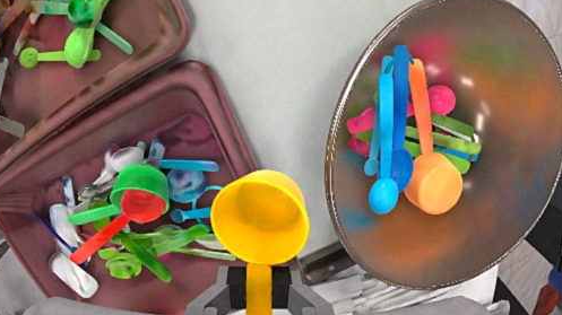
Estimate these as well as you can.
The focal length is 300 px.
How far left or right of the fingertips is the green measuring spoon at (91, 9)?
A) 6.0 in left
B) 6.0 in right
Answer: A) 6.0 in left
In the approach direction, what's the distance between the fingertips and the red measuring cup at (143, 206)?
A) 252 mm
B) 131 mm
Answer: B) 131 mm
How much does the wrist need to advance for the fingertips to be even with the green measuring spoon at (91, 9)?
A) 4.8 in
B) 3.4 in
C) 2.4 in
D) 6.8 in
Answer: A) 4.8 in
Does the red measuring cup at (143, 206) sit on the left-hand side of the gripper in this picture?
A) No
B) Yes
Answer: B) Yes
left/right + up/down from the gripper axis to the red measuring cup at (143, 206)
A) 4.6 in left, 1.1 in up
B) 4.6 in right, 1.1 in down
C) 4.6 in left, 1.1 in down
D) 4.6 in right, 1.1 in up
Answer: C) 4.6 in left, 1.1 in down
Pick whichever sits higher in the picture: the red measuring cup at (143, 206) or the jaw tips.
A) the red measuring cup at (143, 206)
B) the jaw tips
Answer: A) the red measuring cup at (143, 206)
